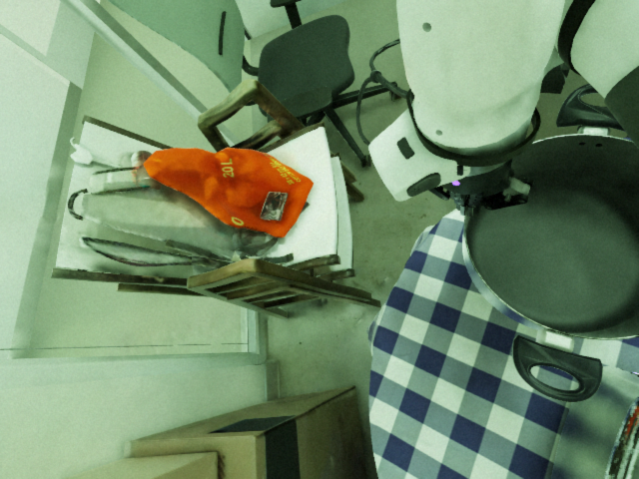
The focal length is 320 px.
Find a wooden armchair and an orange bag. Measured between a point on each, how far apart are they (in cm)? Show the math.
Wooden armchair: at (244, 295), depth ≈ 91.9 cm
Orange bag: at (264, 192), depth ≈ 98.8 cm
Offset across the image ≈ 30.7 cm
Depth offset = 98.8 − 91.9 = 6.9 cm
Straight-line distance = √(offset across the image² + depth offset²) = √(30.7² + 6.9²) = 31.5 cm
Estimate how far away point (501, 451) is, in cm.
49.6
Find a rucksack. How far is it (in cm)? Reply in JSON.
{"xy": [179, 212], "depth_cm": 91.0}
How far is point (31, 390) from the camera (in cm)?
60.7
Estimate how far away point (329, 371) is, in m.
1.359
